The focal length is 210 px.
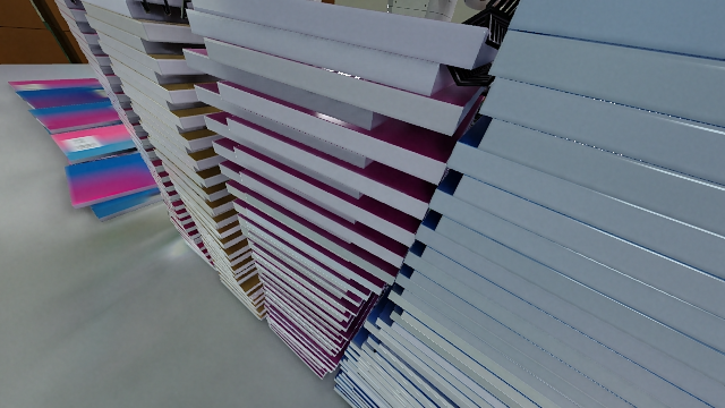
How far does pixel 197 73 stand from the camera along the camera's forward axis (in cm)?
9.9

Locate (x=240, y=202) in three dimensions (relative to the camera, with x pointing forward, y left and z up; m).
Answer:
(0.120, 0.069, 0.001)

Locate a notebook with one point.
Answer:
(303, 227)

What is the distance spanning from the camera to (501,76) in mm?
35

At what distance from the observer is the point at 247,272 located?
0.680 ft

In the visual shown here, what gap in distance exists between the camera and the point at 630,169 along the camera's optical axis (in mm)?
32

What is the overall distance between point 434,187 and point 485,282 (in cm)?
2.8

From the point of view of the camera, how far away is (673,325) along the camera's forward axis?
3.8 centimetres

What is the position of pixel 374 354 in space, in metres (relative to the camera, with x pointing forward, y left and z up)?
(0.116, -0.006, -0.082)

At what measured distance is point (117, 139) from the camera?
49.1cm

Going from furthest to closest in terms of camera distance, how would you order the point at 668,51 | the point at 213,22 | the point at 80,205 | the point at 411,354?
the point at 80,205, the point at 411,354, the point at 213,22, the point at 668,51

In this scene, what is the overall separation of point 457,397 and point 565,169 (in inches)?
3.98

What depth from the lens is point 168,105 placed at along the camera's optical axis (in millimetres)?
104

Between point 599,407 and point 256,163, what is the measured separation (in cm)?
12.6

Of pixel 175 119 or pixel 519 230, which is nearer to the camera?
pixel 519 230

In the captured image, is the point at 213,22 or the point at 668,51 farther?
the point at 213,22

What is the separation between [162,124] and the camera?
0.401 feet

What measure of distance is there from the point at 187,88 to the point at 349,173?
0.098 m
